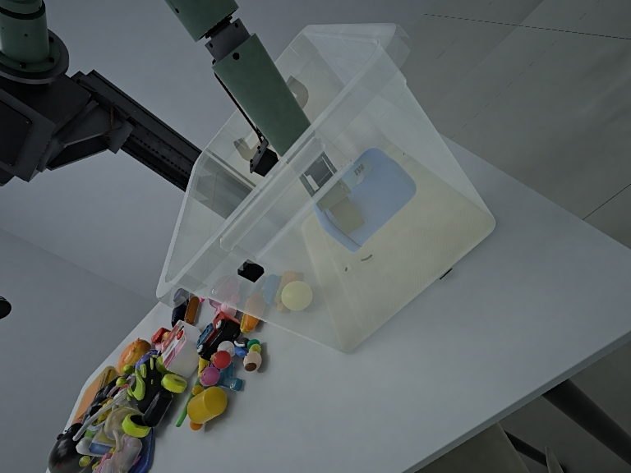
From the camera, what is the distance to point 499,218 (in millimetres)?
370

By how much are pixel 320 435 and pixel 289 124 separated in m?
0.327

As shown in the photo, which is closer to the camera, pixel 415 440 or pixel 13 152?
pixel 415 440

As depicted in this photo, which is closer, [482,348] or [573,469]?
[482,348]

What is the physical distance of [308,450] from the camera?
38.6 cm

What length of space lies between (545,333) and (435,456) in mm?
136

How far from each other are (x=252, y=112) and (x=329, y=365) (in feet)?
1.003

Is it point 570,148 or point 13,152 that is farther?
point 570,148

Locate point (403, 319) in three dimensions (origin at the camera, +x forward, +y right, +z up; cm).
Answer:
(39.0, 9.7, -9.2)

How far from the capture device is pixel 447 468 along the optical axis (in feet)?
1.771

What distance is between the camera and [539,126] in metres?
1.369

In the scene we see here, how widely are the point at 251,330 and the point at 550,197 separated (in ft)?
3.594

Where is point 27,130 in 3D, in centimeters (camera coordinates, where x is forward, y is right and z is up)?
(86.1, -70.5, 26.1)

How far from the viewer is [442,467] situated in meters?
0.545

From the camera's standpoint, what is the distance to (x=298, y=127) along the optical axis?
30.3 cm

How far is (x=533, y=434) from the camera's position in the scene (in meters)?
0.857

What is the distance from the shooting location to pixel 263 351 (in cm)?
55.6
